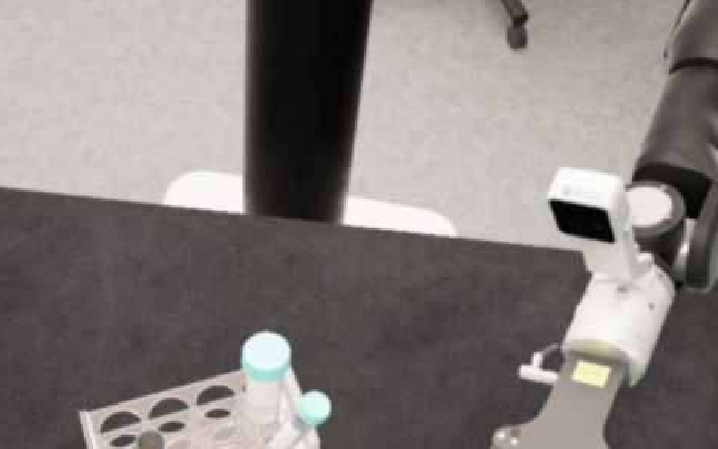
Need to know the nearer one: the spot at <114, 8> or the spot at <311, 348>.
the spot at <311, 348>

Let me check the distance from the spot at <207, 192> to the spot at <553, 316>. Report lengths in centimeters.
89.0 cm

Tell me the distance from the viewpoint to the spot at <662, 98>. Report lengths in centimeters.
84.5 cm

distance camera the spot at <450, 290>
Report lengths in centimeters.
93.2 cm

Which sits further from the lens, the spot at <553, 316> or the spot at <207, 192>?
the spot at <207, 192>

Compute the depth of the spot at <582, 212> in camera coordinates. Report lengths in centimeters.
61.5 cm

